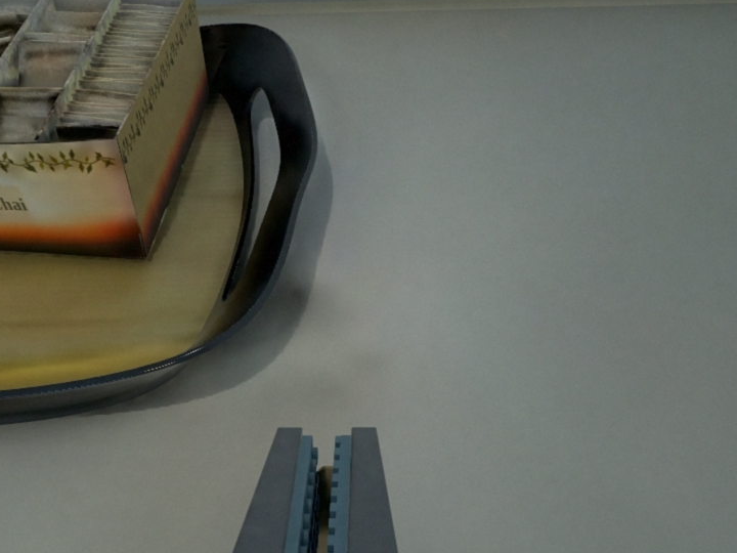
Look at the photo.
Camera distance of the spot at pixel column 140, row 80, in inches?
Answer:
15.5 inches
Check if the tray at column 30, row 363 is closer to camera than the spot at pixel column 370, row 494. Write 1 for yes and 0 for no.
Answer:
0
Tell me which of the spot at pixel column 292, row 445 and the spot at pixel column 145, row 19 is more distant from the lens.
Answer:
The spot at pixel column 145, row 19
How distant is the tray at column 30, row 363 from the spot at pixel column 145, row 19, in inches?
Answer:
7.7 inches
